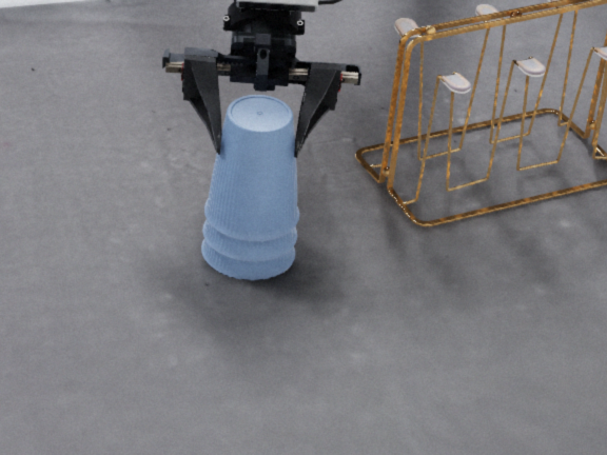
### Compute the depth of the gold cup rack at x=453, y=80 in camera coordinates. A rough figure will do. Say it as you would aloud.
One hundred ninety-three centimetres

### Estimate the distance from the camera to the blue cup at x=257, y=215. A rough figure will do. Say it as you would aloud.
One hundred eighty-seven centimetres

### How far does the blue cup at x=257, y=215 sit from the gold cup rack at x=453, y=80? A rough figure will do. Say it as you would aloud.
Twenty-two centimetres

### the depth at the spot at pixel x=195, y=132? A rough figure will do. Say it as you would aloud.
Two hundred nine centimetres

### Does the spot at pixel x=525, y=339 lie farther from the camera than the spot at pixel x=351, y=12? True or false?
False

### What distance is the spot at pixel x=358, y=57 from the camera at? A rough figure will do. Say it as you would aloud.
Two hundred twenty-two centimetres

